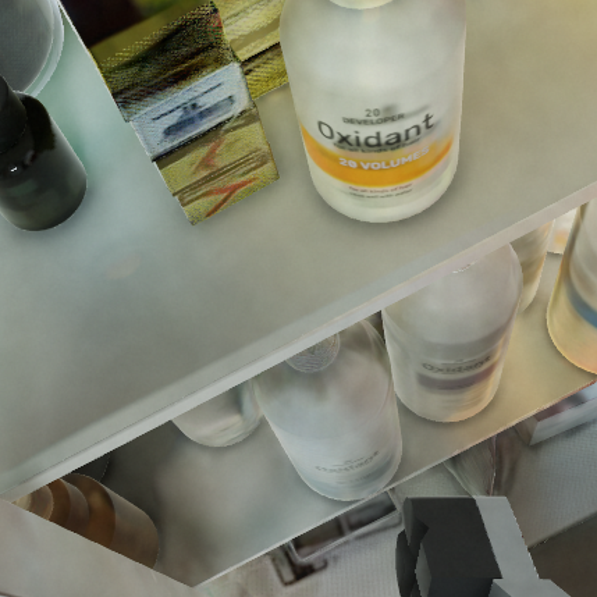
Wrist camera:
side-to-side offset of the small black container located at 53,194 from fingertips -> Left 6.3 cm.
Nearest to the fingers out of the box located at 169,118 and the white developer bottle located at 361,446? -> The box.
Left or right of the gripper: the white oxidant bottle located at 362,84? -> Right.
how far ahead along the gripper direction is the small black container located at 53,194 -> Around 27.1 cm.
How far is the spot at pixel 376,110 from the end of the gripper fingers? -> Around 21.2 cm.
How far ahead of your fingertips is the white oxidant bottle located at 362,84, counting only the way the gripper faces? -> Around 19.6 cm.
